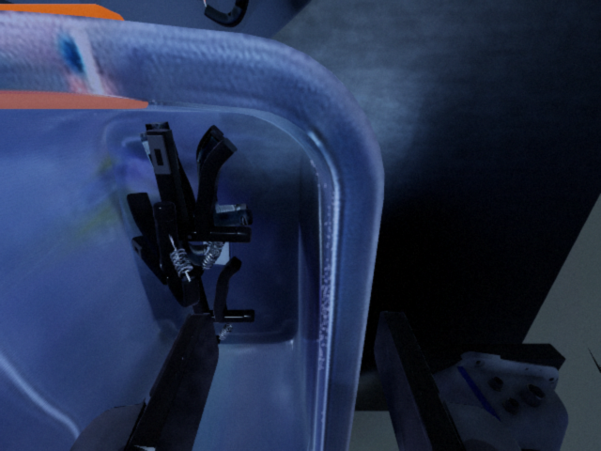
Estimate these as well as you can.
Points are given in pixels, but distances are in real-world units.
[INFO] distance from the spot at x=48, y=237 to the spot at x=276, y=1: 281 mm
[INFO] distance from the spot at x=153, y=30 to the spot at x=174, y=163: 186 mm
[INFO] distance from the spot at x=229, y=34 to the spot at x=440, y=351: 476 mm
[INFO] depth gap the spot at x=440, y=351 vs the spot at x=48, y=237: 175 mm
